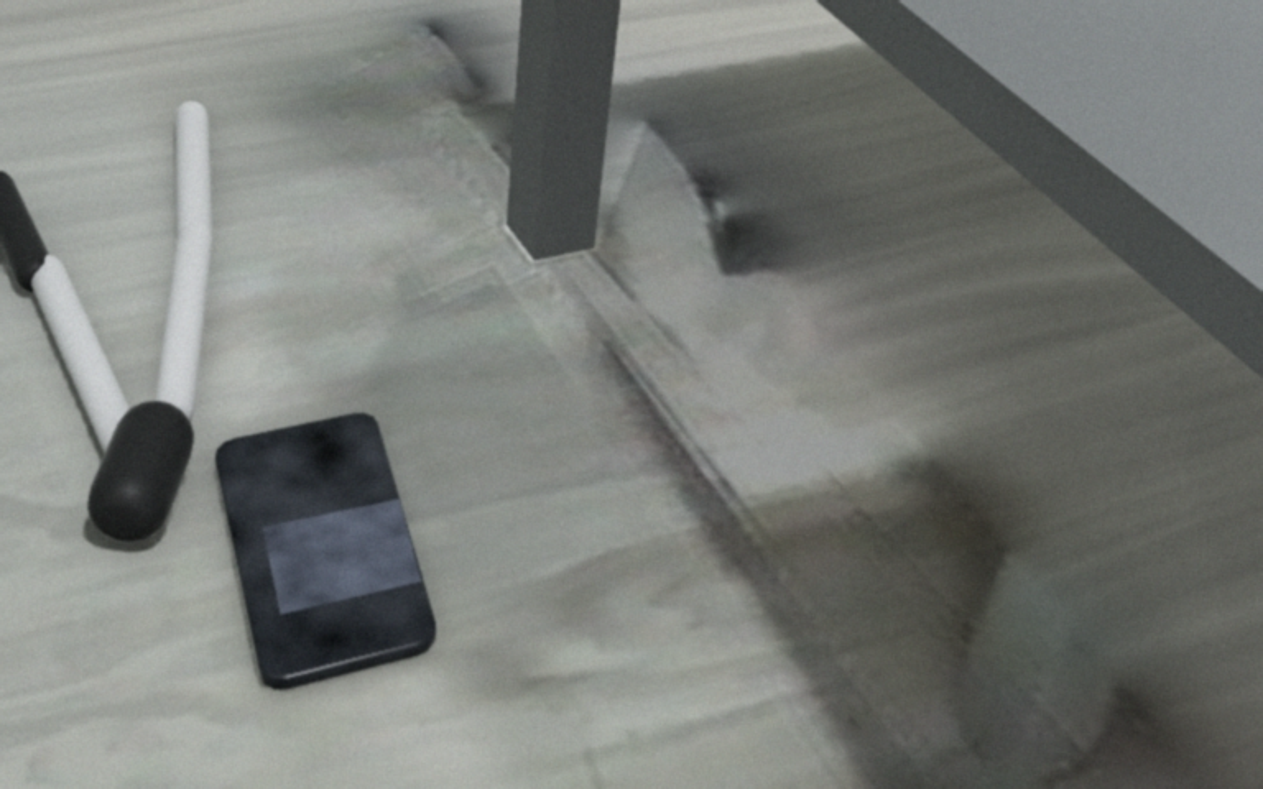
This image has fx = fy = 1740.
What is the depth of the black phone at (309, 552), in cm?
80.6
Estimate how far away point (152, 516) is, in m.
0.799
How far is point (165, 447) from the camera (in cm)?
82.0
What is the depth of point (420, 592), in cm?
79.9
